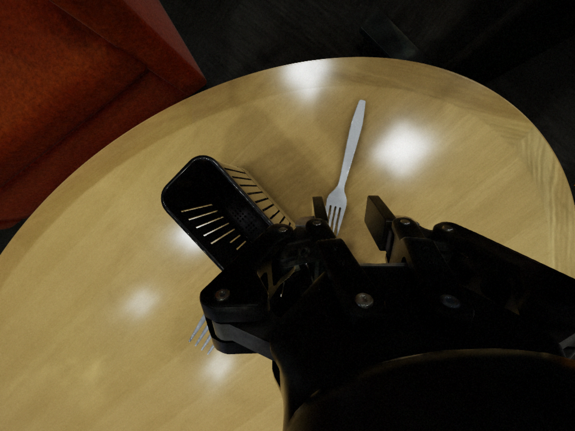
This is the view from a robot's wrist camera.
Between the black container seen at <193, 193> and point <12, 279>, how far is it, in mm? 376
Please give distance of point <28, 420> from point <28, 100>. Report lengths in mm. 580
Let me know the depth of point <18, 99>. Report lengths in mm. 438
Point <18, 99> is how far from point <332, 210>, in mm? 618
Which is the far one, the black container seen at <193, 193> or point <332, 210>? point <332, 210>
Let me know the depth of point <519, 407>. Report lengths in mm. 30
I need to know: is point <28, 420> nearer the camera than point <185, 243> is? no
